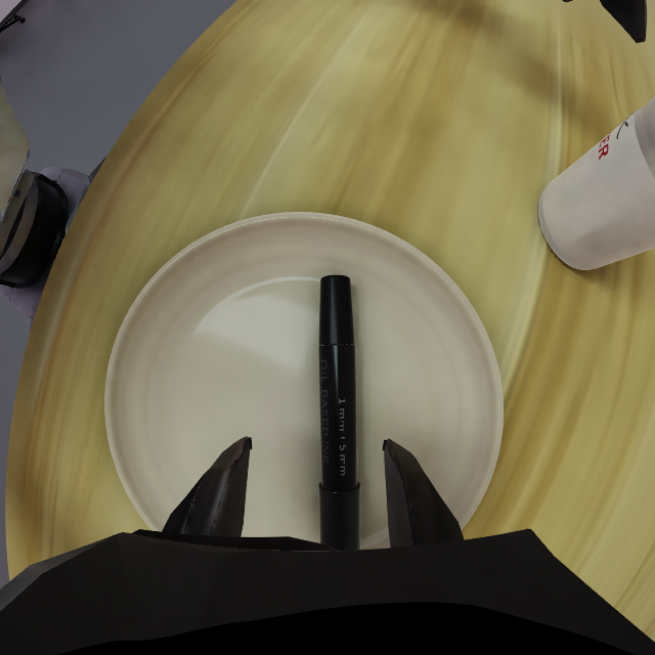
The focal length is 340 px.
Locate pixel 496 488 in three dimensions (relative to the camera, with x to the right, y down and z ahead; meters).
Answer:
(0.094, 0.090, 0.157)

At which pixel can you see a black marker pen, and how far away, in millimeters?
[343,373], 141 millimeters

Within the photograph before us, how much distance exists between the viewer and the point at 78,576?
0.01 m

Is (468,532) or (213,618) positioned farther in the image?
(468,532)

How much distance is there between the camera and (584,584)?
0.01 meters

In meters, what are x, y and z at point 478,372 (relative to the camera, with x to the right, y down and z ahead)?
(0.071, 0.021, 0.147)

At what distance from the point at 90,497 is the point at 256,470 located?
12.2 centimetres

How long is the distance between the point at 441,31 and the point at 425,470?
1.005ft

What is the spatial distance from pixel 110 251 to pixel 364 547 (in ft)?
0.72

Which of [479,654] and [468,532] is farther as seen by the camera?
[468,532]

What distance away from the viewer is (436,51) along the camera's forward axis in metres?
0.18

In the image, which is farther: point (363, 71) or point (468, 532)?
point (363, 71)

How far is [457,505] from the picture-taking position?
0.14 m

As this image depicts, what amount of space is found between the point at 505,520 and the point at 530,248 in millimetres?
159

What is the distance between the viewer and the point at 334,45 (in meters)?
0.18

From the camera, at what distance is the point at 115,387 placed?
145mm

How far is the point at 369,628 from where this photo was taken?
1.6 centimetres

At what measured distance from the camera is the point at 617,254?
0.406 feet
